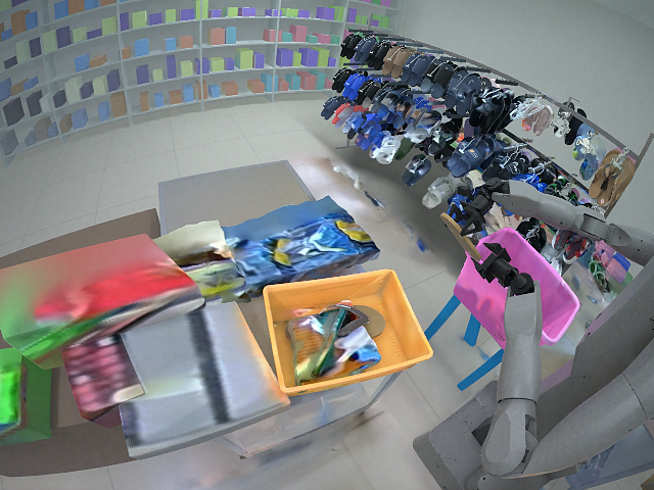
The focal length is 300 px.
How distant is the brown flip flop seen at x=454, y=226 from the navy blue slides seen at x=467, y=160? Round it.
0.93 meters

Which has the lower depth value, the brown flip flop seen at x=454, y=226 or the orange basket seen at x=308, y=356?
the orange basket

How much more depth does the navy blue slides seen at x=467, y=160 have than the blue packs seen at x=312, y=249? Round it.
0.67 meters

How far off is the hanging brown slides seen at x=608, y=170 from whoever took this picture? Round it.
0.96 meters

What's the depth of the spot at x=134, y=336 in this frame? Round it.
0.61 meters

